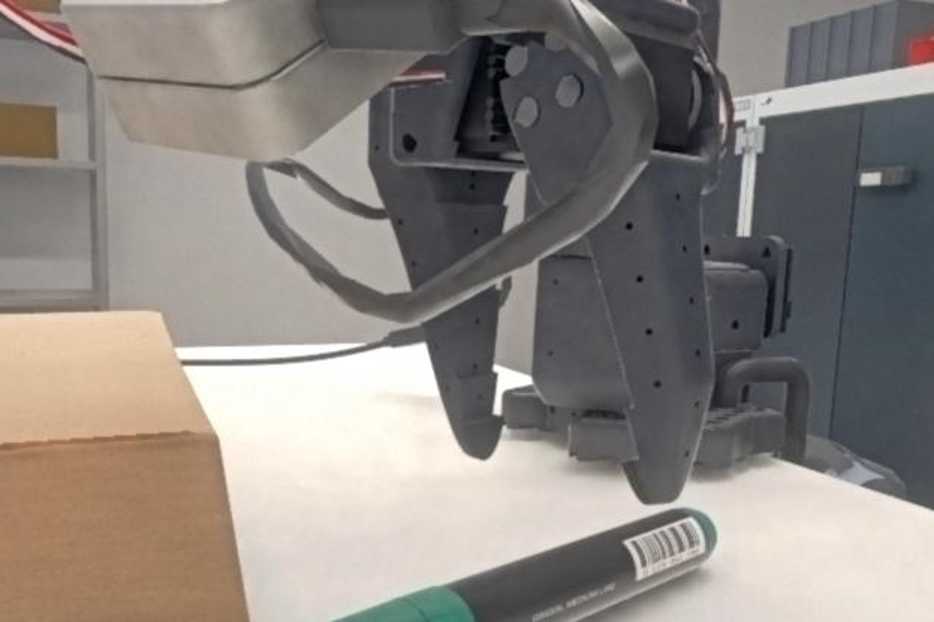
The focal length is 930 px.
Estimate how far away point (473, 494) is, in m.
0.311
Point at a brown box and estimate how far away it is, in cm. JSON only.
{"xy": [15, 468], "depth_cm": 17.6}
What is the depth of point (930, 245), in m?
1.813
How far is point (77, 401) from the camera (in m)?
0.215
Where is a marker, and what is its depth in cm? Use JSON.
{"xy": [609, 576], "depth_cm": 20.9}
